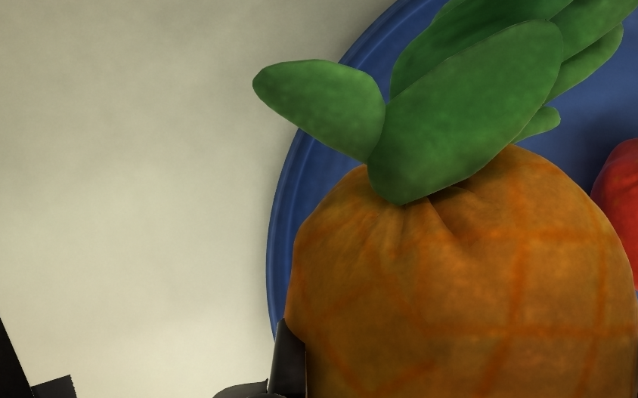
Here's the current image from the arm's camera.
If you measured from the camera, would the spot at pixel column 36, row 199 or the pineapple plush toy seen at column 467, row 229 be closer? pineapple plush toy seen at column 467, row 229
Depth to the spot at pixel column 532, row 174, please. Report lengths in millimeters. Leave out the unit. 133
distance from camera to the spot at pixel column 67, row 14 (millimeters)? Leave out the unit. 243
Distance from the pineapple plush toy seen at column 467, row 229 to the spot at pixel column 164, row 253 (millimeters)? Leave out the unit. 170
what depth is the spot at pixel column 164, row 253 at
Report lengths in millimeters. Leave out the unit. 266
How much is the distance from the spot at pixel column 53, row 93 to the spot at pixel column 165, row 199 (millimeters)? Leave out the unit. 59
